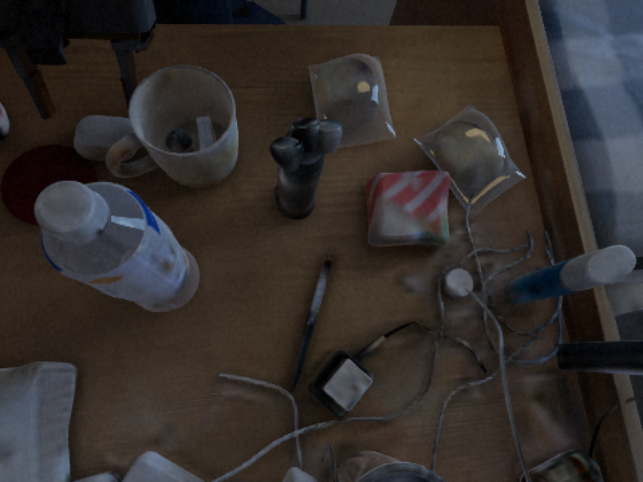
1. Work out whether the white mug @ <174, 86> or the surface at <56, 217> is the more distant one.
The white mug @ <174, 86> sits farther back.
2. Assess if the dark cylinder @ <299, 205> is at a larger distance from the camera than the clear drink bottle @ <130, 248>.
yes
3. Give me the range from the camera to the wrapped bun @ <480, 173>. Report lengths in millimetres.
Roughly 428 mm.
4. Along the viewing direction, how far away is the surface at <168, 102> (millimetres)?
407 mm or so.
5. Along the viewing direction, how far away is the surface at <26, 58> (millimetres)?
I'd estimate 359 mm.
